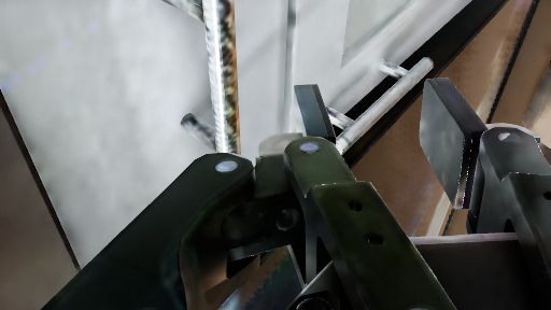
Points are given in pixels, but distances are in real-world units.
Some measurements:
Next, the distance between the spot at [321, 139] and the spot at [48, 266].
Around 6.6 inches, point to point.
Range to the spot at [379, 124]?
Approximately 18.4 inches.
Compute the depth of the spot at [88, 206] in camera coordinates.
Estimated at 10.2 inches.
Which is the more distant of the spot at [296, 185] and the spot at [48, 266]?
I think the spot at [48, 266].
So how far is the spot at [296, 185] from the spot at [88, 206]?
Roughly 6.8 inches in a straight line.
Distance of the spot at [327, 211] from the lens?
I'd say 3.8 inches.
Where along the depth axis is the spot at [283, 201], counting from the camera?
It's 4.7 inches away.
